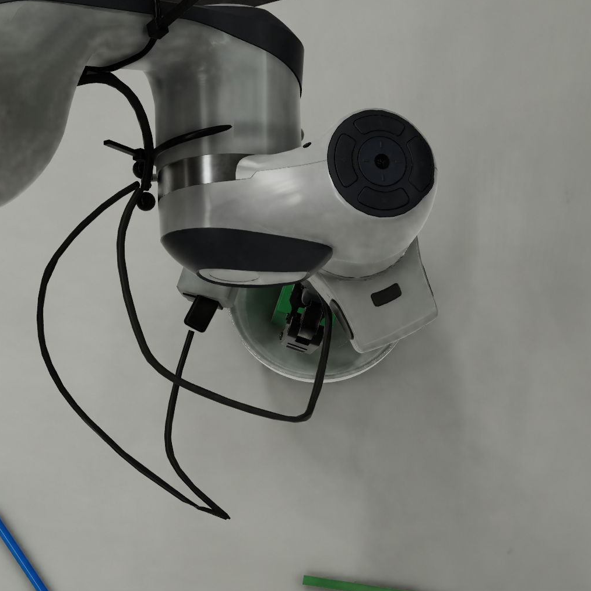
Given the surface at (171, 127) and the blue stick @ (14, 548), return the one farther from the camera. the blue stick @ (14, 548)
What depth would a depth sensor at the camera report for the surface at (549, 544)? 4.7 feet
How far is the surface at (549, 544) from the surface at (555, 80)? 1.4 feet
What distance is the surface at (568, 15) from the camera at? 5.1 feet
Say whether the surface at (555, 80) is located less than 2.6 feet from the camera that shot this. no
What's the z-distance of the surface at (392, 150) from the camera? 3.5 feet
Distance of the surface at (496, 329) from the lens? 4.8 feet
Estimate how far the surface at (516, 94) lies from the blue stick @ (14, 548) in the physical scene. 1.9 feet
